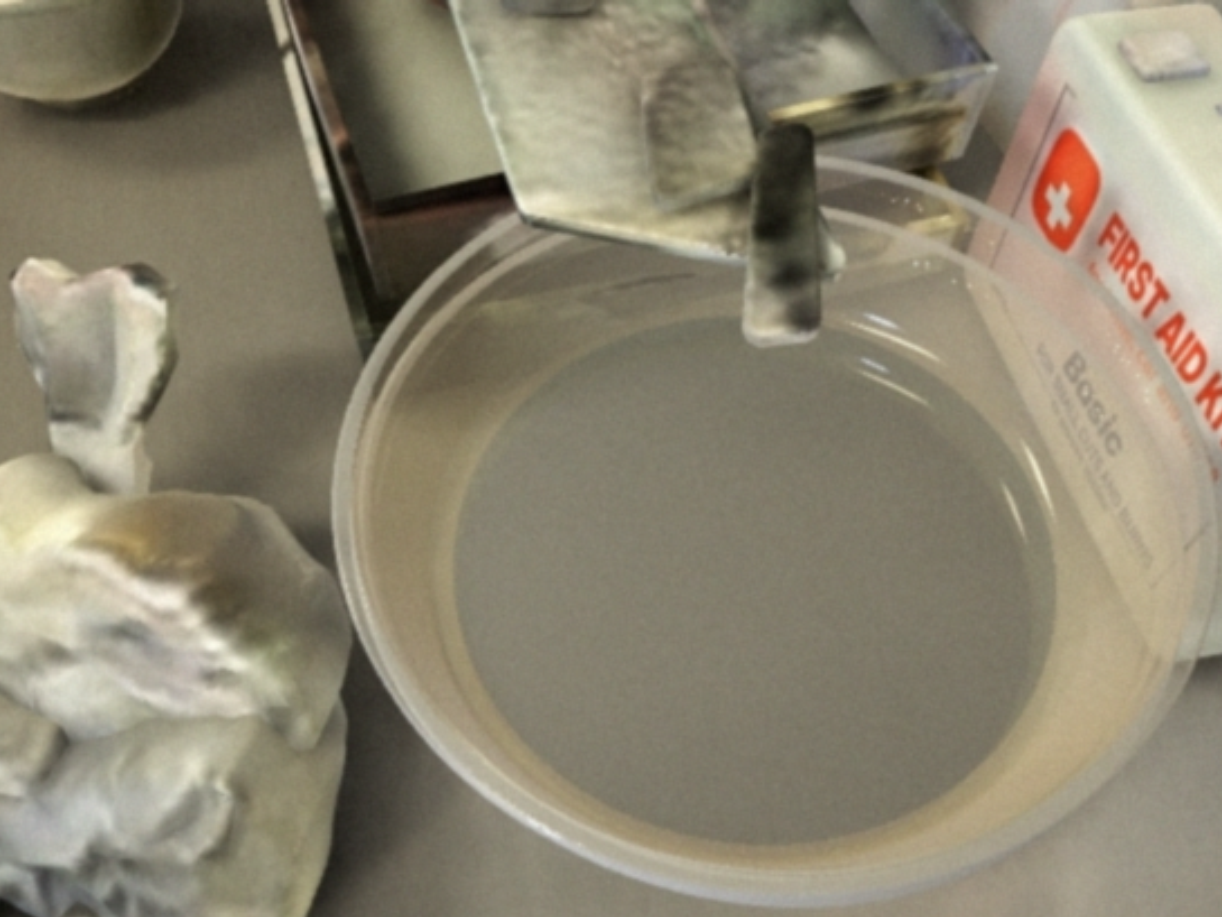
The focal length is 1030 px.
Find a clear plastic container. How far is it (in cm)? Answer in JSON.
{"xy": [633, 530], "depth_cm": 37.0}
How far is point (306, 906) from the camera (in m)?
0.300
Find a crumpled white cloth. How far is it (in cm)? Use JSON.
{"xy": [126, 631], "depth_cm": 29.7}
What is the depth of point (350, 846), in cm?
32.8
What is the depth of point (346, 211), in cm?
47.2
